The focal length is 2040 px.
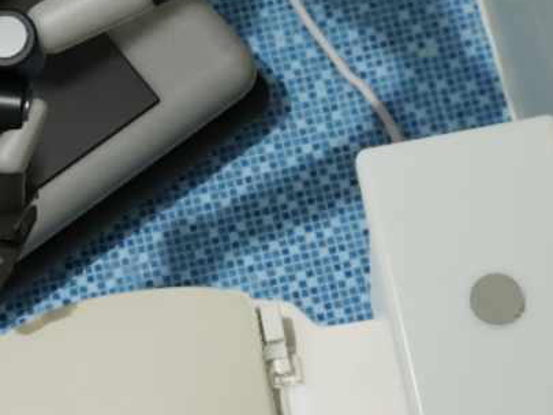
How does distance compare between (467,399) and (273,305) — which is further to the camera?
(273,305)

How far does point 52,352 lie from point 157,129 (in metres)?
0.448

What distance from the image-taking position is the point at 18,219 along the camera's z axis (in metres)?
2.068

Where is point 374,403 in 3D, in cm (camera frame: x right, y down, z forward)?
(10.7, 21.4, 222.1)

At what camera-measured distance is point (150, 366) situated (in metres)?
2.188

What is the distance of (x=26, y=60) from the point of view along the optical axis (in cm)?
203.5

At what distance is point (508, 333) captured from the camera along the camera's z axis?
1832 mm

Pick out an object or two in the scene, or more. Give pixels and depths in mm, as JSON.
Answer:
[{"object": "white hose", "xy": [331, 53], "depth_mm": 2770}]

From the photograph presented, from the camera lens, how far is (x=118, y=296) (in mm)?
2230

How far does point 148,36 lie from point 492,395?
0.941 metres

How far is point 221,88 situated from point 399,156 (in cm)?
71.5

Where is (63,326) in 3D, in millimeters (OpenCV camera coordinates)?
(-232, 130, 2218)

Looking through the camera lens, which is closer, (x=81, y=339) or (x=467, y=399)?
(x=467, y=399)

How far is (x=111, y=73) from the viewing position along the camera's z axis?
2.571 metres

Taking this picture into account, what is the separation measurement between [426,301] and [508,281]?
2.99 inches

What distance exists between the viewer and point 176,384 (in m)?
2.179

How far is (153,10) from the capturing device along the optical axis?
8.553ft

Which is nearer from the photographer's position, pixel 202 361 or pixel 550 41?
pixel 202 361
